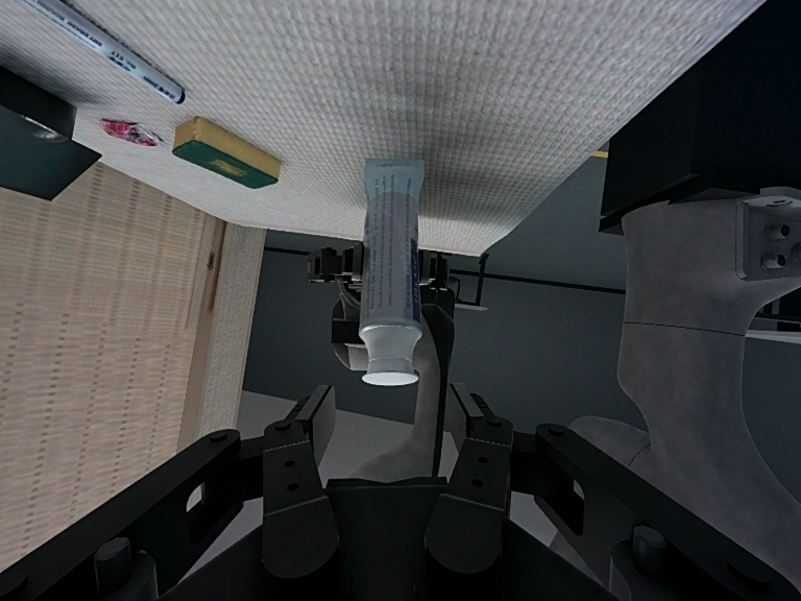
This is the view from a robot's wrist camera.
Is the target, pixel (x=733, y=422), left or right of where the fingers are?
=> Right
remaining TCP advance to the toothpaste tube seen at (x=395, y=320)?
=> 21 millimetres
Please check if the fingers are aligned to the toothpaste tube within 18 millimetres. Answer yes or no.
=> No
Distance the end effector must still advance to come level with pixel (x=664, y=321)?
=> 196 millimetres
